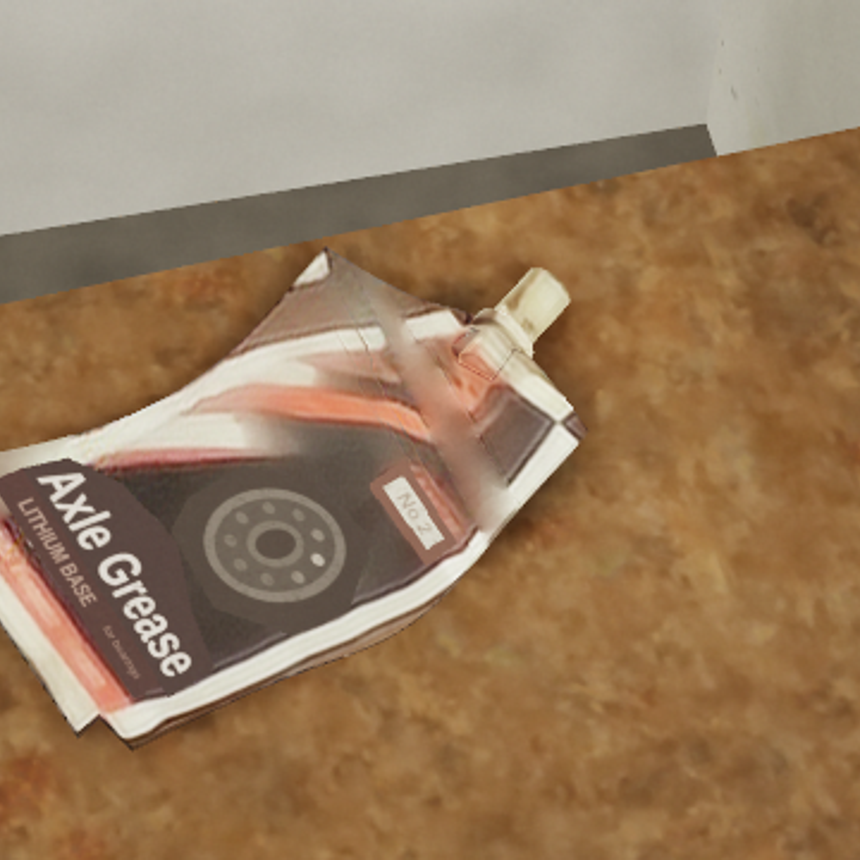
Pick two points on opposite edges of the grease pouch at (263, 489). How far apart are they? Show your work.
Actual size ≈ 17.2 cm
Edge pixels: (0, 624), (532, 352)
Size in pixels = √((532 - 0)² + (624 - 352)²) = 598 px
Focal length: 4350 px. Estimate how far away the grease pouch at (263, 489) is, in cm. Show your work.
Depth = focal length × actual size / size in pixels = 4350 × 17.2 / 598 = 125.1 cm
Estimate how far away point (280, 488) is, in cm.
123.5
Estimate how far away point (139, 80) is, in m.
2.222
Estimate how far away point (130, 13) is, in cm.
218.0
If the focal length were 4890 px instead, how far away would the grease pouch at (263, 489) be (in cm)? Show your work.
Depth = focal length × actual size / size in pixels = 4890 × 17.2 / 598 = 140.6 cm
